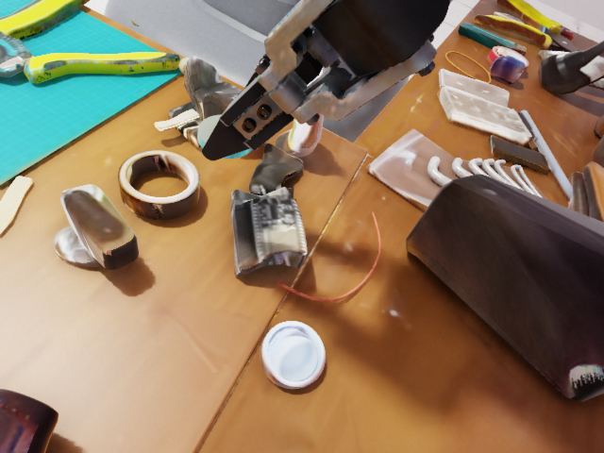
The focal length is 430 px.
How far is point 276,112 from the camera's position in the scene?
0.168 m

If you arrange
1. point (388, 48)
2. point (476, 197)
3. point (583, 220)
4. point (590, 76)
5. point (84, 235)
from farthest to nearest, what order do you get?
point (590, 76) → point (583, 220) → point (476, 197) → point (84, 235) → point (388, 48)

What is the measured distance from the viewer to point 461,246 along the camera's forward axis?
0.243 metres

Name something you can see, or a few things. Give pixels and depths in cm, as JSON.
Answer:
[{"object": "yellow wire stripper", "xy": [11, 34], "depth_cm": 31.0}, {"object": "yellow pliers", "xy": [544, 25], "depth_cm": 61.4}, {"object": "teal bar", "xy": [489, 37], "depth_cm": 53.8}, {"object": "black case", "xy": [477, 239], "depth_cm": 23.4}]

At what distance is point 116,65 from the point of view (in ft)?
1.032

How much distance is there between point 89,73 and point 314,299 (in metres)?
0.235

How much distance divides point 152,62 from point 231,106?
0.191 metres

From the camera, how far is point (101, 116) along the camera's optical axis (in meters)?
0.288

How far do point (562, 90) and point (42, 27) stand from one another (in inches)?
20.64

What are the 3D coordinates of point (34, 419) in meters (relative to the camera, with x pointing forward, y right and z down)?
(0.141, -0.088, 0.063)

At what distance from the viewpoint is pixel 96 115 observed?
287mm

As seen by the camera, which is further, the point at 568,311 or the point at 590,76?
the point at 590,76

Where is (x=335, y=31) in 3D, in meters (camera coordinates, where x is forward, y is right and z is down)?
(0.131, 0.010, -0.059)

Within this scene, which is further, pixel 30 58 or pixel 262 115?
pixel 30 58

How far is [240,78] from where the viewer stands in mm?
656

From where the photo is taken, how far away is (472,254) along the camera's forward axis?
0.240 meters

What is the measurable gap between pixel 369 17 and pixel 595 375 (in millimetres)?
215

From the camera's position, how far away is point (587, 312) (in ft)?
0.707
